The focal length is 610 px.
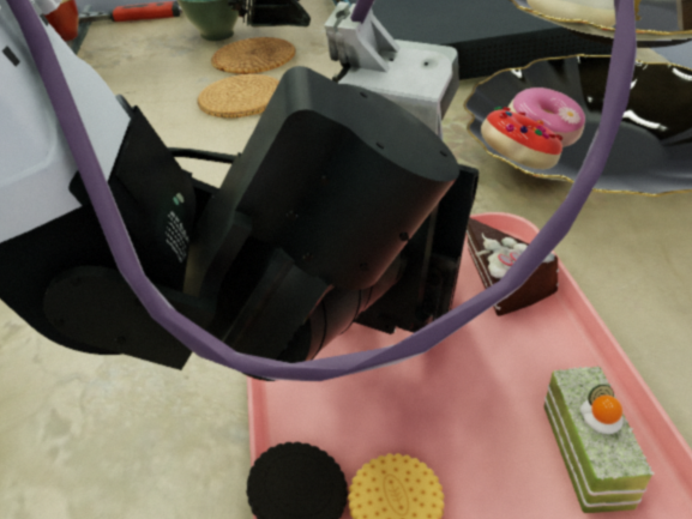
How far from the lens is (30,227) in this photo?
7.59 inches

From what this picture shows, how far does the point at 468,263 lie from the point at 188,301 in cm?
27.4

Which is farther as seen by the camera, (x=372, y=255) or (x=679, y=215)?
(x=679, y=215)

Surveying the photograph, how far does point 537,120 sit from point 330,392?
31.2 centimetres

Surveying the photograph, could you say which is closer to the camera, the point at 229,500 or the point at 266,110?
the point at 266,110

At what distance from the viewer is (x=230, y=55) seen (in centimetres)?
78.1

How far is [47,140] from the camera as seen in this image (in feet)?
0.593

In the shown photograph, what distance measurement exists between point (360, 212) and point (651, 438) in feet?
0.741

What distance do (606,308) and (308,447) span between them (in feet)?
0.723

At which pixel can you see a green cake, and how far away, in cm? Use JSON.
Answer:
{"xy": [591, 402], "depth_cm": 30.0}

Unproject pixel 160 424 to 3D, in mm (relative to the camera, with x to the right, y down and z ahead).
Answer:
(-111, 98, 362)

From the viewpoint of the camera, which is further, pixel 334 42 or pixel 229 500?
pixel 229 500

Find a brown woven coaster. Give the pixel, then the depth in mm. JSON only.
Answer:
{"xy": [215, 96], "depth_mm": 687}

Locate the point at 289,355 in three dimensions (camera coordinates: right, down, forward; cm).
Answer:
(-2.3, 3.9, 24.8)

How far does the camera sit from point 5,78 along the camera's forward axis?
0.171 metres

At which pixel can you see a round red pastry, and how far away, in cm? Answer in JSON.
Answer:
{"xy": [547, 146], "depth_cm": 48.5}

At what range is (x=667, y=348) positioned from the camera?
14.98 inches

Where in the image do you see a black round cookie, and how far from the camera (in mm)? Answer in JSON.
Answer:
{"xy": [281, 496], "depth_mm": 301}

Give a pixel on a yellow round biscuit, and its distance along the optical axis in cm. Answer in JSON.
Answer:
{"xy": [402, 512], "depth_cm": 29.7}

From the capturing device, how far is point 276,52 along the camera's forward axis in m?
0.779

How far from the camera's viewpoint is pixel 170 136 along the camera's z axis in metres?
0.639

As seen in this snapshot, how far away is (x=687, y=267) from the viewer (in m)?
0.433
